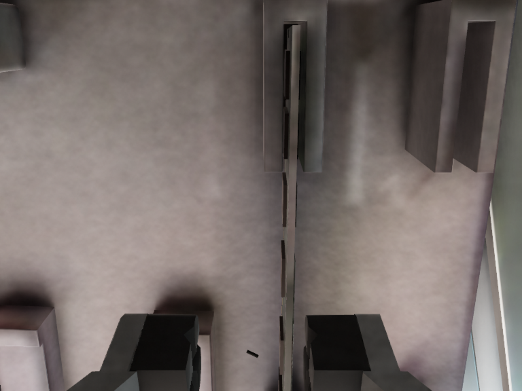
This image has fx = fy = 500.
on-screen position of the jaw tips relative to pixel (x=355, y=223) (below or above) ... Below
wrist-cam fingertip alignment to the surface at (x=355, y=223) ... Right 2.8 cm; up 0.6 cm
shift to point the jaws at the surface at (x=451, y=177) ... Right 5.2 cm; up 1.9 cm
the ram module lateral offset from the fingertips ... Right 0.8 cm
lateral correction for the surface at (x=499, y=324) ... Right
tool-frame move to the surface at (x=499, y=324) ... Right 7.5 cm; down 3.1 cm; forward 4.0 cm
